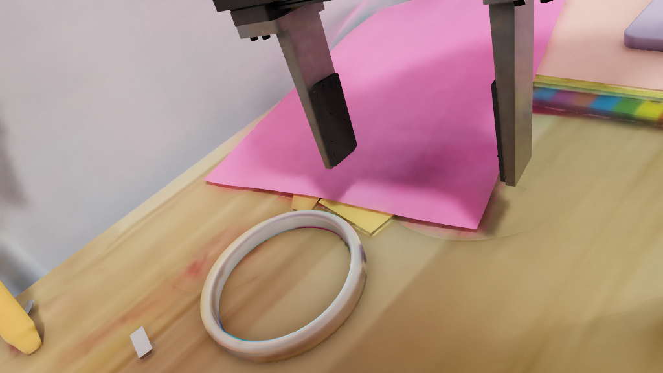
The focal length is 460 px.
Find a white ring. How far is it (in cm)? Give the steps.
Location: (342, 305)
Edge pixels: (214, 339), (356, 233)
Apparent span = √((356 - 214)² + (339 - 233)²) = 177 px
Actual span ≈ 8.8 cm
Depth = focal length · actual span / apparent span = 460 · 8.8 / 177 = 22.9 cm
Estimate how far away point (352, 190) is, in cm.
27.9
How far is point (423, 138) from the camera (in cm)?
29.2
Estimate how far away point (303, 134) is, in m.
0.348
